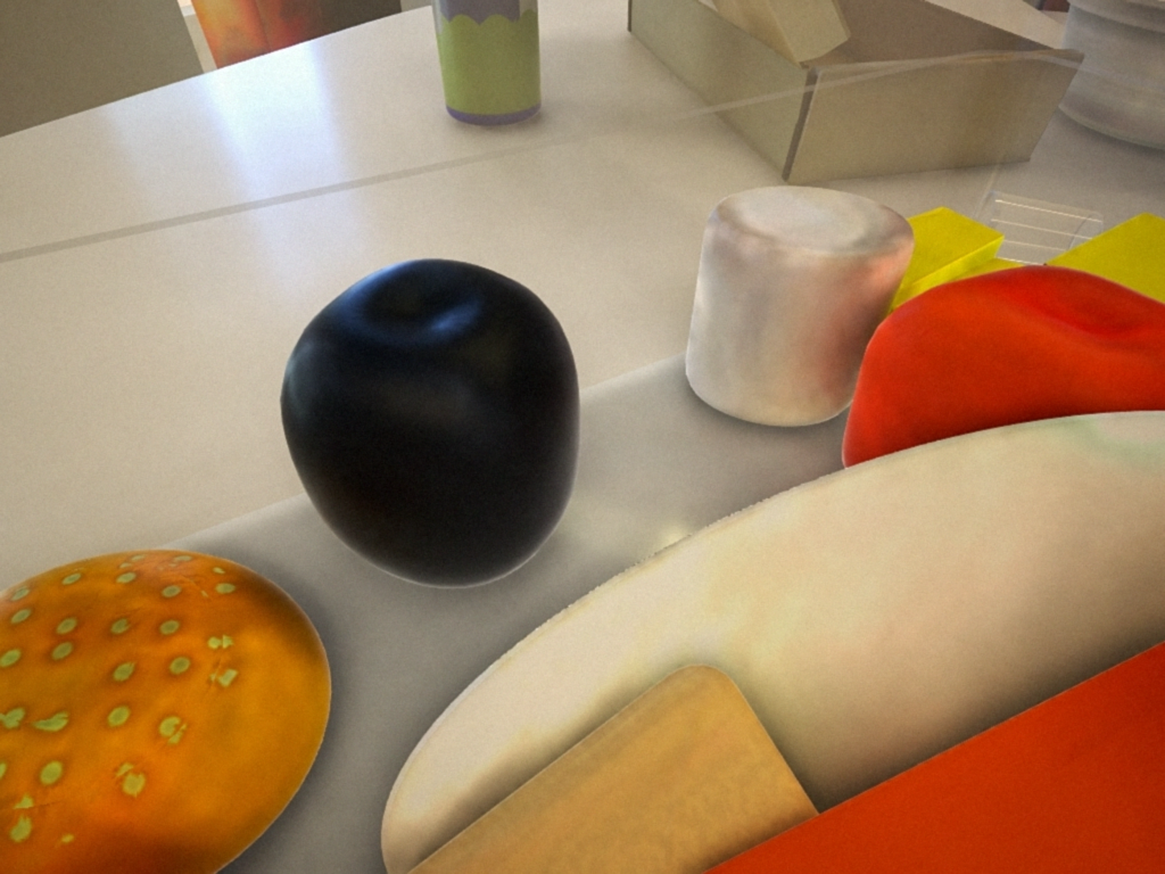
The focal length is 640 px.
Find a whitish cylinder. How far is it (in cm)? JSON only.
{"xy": [818, 258], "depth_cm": 13.3}
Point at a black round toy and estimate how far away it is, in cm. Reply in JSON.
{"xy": [373, 406], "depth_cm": 9.6}
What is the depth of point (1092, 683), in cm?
7.5
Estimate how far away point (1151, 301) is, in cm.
11.1
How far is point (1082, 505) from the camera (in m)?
0.091
